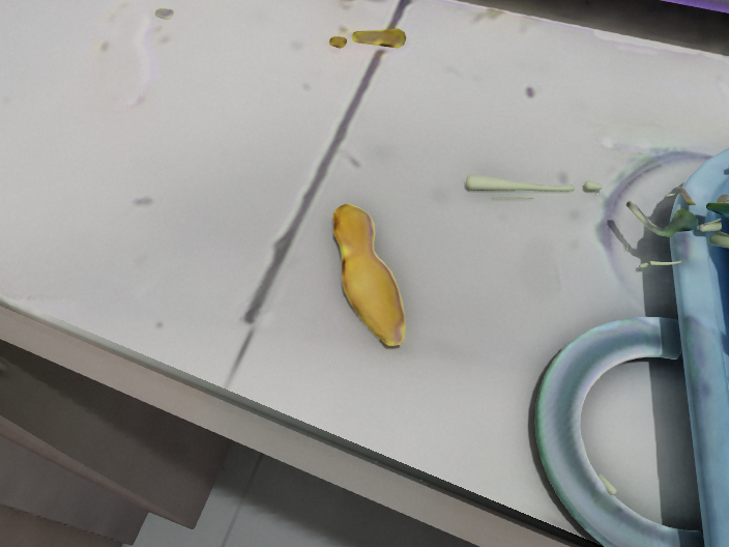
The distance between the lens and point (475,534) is 238 millimetres.
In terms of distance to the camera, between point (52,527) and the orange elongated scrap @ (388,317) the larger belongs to point (52,527).
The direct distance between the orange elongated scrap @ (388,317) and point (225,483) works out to 829 millimetres.
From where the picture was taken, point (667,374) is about 206 millimetres away.
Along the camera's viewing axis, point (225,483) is 957 millimetres out.
